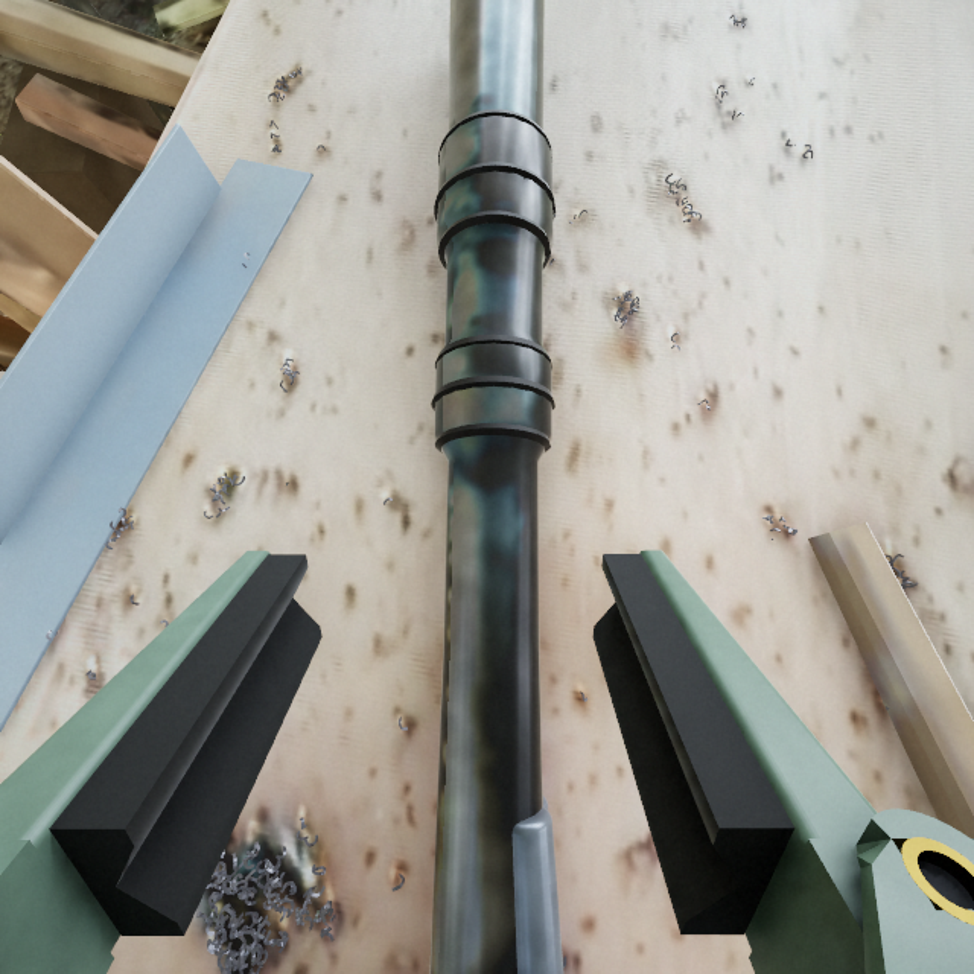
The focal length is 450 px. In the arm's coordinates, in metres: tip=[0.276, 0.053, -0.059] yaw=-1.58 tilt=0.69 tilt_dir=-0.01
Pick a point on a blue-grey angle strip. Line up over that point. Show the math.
Blue-grey angle strip: at (178, 309)
Going straight down, the gripper lands at: (460, 582)
Gap right in the image ≈ -0.099 m
Gap up in the image ≈ 0.094 m
Image right, in the arm's axes = (cos(yaw), sin(yaw)) = (cos(-1.58), sin(-1.58)) = (-0.009, -1.000)
Image up, in the arm's axes = (-sin(yaw), cos(yaw)) = (1.000, -0.009)
Move = gap right * image right + gap up * image up = -0.099 * (-0.009, -1.000) + 0.094 * (1.000, -0.009) = (0.095, 0.098) m
New position = tip + move = (0.276, 0.053) + (0.095, 0.098) = (0.371, 0.151) m
Distance to move = sqrt(0.095^2 + 0.098^2) = 0.136 m
Lined up to begin with (within 0.02 m)? 0.136 >= 0.02, so no
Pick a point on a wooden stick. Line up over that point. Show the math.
Wooden stick: at (881, 630)
Going straight down, the gripper lands at: (460, 582)
Gap right in the image ≈ 0.110 m
Gap up in the image ≈ -0.012 m
Image right, in the arm's axes = (cos(yaw), sin(yaw)) = (cos(-1.58), sin(-1.58)) = (-0.009, -1.000)
Image up, in the arm's axes = (-sin(yaw), cos(yaw)) = (1.000, -0.009)
Move = gap right * image right + gap up * image up = 0.110 * (-0.009, -1.000) + (-0.012) * (1.000, -0.009) = (-0.013, -0.110) m
New position = tip + move = (0.276, 0.053) + (-0.013, -0.110) = (0.263, -0.057) m
Distance to move = sqrt((-0.013)^2 + (-0.110)^2) = 0.111 m
Lined up to begin with (within 0.02 m)? 0.111 >= 0.02, so no
